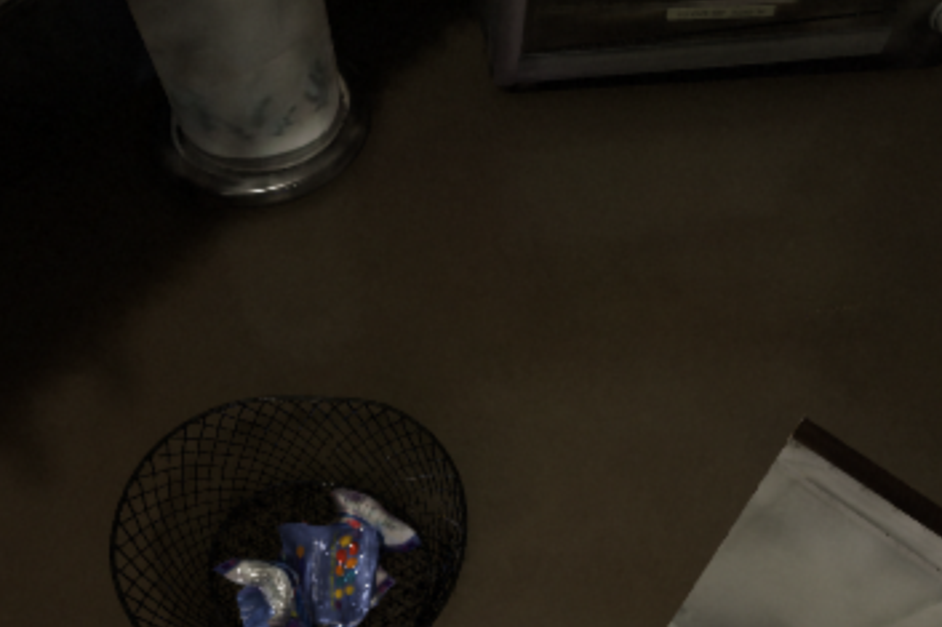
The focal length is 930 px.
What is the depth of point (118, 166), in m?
0.747
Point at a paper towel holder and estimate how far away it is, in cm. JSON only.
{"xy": [297, 180], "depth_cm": 74.0}
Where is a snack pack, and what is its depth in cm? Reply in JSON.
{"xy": [262, 596], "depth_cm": 56.2}
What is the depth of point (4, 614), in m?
0.602
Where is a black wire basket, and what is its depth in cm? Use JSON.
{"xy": [428, 622], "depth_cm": 52.1}
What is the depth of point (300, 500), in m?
0.654
